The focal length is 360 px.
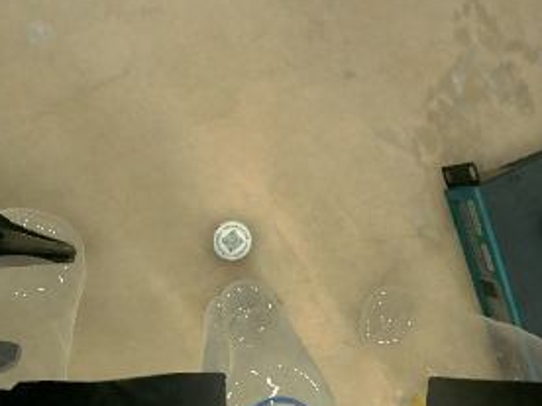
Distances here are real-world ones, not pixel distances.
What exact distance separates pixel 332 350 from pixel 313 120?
197 mm

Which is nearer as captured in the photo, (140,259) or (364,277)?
(140,259)

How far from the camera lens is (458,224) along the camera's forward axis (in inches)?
12.18

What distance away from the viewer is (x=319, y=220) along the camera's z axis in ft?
0.983

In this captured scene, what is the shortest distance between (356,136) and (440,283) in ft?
0.515

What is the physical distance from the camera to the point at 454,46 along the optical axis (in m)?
0.318

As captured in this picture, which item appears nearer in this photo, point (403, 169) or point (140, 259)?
point (140, 259)

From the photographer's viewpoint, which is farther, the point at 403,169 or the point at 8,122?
the point at 403,169

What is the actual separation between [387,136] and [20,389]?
1.032 ft

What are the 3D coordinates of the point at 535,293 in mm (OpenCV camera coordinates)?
(226, 77, 277)

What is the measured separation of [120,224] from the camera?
0.918 feet

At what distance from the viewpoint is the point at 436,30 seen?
316 millimetres

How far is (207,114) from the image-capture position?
28.9cm

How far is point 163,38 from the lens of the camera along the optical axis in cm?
28.5

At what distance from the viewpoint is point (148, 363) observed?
0.923 ft

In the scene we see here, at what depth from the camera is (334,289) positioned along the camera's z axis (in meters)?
0.301

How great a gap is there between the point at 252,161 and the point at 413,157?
145 millimetres

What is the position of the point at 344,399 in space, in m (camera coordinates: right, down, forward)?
(0.066, 0.170, 0.301)

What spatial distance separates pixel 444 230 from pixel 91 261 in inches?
11.63

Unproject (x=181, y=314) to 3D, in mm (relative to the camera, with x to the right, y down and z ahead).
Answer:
(-66, 87, 285)

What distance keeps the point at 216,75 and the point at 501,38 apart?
0.275m
